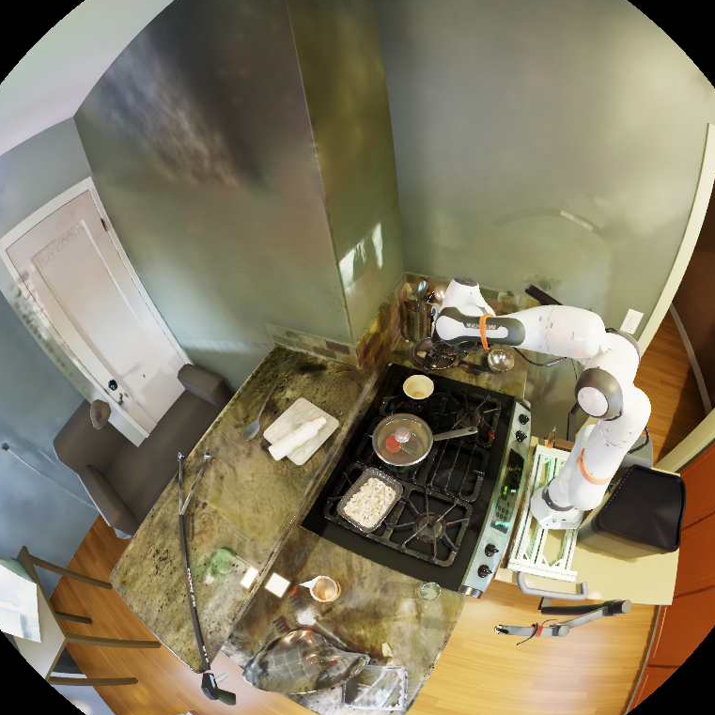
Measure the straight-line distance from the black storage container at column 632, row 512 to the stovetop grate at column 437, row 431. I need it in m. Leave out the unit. 0.787
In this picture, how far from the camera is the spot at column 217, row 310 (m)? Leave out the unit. 1.375
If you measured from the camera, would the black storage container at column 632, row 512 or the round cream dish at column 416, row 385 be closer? black storage container
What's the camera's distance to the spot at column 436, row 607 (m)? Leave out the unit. 0.689
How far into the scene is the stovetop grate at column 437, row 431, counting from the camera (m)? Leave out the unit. 1.089
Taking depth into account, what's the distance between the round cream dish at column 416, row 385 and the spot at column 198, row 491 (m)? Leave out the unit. 0.891
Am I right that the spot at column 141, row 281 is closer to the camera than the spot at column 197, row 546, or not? nope
